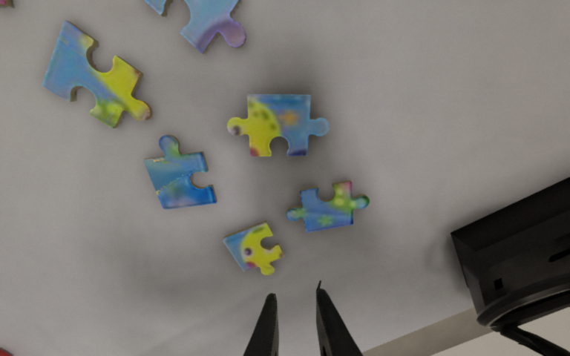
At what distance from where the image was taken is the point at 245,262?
0.421 ft

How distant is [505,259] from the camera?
0.11 m

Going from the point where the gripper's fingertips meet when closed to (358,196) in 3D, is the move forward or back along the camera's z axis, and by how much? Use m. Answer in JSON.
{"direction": "forward", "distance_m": 0.023}

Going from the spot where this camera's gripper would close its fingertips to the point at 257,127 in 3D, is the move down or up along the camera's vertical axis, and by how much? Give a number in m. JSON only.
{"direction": "up", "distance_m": 0.081}

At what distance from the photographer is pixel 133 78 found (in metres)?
0.09

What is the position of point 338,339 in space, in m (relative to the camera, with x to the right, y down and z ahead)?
(0.017, 0.051, 0.063)

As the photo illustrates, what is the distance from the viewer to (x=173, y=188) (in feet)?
0.35

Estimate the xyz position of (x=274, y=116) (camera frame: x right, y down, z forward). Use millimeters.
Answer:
(-5, -30, 95)

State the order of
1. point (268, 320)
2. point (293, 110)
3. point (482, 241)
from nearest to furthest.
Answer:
point (268, 320) → point (293, 110) → point (482, 241)

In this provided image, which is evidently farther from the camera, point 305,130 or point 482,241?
point 482,241

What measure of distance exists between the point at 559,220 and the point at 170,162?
0.683ft

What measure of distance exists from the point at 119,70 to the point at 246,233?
0.322 feet

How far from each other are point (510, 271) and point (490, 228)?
0.080 feet

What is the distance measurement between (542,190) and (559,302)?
6.4cm

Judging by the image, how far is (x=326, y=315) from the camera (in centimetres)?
7.3

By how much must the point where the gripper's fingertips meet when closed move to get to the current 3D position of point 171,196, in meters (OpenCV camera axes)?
(-0.067, -0.047, 0.015)

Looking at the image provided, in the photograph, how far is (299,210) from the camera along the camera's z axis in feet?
0.38

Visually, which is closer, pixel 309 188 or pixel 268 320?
pixel 268 320

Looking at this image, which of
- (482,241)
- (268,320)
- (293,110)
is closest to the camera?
(268,320)

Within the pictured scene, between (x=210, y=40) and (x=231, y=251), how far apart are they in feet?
0.36

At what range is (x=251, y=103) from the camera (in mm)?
92

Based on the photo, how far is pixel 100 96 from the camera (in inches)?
3.42

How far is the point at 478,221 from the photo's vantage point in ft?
0.43

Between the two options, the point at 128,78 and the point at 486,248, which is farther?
the point at 486,248

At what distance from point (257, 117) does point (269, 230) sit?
6.6 centimetres

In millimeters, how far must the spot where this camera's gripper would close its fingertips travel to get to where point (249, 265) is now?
47

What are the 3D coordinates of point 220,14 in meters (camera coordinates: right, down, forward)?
(-0.026, -0.065, 0.079)
